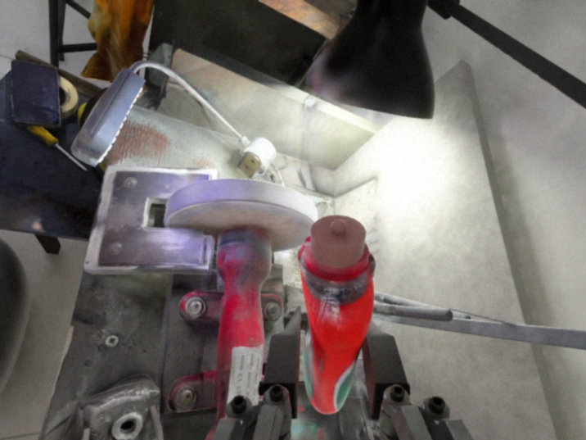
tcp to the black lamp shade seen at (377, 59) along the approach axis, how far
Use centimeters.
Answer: Approx. 12.6 cm
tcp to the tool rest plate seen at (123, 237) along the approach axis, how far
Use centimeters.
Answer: Approx. 10.0 cm
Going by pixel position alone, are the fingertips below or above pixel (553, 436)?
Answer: Above
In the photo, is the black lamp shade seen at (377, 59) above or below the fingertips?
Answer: Above
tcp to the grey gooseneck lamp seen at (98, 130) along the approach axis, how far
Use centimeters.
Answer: Approx. 5.6 cm
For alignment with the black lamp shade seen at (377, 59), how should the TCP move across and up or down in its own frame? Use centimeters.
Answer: 4.0 cm to the right, 13.8 cm up
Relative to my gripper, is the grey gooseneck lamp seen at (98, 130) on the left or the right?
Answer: Left
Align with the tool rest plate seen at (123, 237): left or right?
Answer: Left
